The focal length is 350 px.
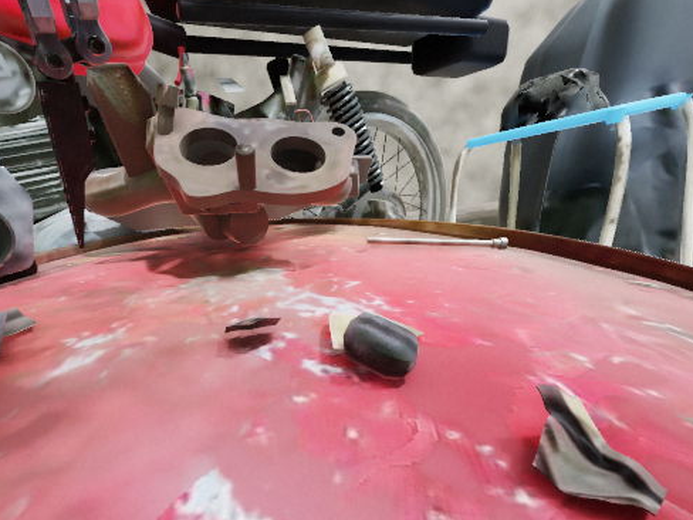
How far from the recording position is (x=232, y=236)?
31.2 centimetres

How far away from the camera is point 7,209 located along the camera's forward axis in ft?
0.753

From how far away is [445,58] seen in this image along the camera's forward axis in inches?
34.13

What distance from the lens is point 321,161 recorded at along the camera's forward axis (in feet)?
0.840

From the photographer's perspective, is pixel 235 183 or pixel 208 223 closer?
pixel 235 183

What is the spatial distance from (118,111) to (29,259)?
0.146m

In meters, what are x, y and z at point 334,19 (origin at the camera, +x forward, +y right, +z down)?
(0.614, -0.038, -0.390)

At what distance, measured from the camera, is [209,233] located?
1.037 feet

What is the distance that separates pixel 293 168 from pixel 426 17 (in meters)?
0.596

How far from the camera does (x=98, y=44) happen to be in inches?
3.99

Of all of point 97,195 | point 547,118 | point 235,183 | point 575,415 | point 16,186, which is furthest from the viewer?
point 547,118

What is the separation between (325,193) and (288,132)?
0.189ft

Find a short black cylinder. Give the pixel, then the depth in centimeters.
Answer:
[379, 354], 12.1 centimeters

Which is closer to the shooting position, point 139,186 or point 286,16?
point 139,186

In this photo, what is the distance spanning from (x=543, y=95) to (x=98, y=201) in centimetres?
94.8

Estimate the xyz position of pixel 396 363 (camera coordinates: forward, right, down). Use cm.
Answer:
(12.1, 1.4, 3.4)

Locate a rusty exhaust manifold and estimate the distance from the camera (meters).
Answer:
(274, 171), 0.227 meters

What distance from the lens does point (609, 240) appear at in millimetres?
813

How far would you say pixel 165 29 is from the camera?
49.9 centimetres

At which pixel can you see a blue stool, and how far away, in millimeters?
[659,103], 821 millimeters
